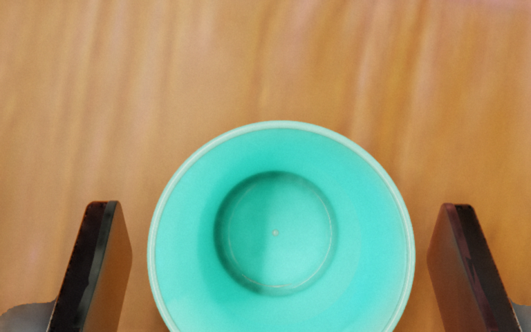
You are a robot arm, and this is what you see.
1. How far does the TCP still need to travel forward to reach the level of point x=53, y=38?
About 6 centimetres.
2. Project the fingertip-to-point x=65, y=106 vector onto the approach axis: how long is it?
About 4 centimetres.
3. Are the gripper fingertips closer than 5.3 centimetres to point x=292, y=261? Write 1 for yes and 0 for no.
1
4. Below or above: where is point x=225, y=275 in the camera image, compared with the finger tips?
Below.
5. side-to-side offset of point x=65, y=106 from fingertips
Left: 7 centimetres.
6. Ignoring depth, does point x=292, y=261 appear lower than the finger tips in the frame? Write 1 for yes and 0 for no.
1.
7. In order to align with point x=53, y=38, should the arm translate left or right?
Left.
